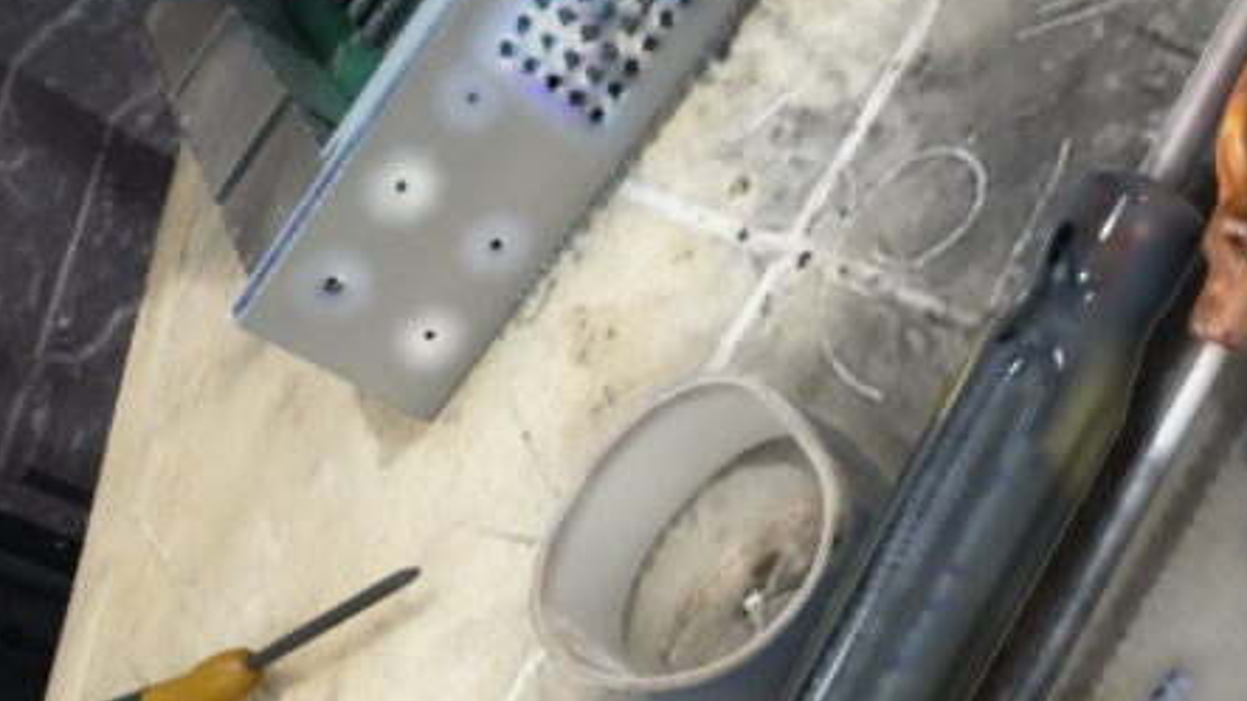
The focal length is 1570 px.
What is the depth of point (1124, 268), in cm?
17.0
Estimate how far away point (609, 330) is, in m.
0.267
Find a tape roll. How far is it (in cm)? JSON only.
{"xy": [646, 465], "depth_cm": 22.4}
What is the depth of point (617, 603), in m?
0.229
